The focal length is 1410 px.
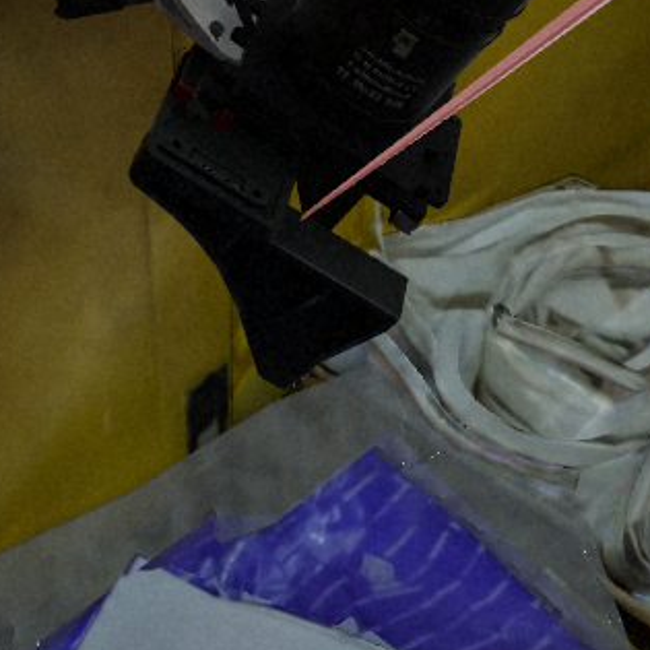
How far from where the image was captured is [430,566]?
0.794 m

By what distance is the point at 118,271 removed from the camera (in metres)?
0.779

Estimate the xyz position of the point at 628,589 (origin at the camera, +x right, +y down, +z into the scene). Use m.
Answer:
(0.161, 0.141, 0.767)

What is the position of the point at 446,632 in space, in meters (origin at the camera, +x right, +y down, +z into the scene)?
(0.064, 0.164, 0.761)

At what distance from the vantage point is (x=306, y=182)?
0.574 m

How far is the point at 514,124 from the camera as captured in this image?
3.586 feet

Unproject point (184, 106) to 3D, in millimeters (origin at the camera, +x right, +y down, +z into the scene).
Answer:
(-45, -71, 453)

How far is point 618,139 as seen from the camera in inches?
49.43

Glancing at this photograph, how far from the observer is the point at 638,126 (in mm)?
1276

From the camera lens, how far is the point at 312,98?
1.500ft

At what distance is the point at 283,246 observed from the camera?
45.1cm

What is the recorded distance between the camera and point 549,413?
2.814 feet
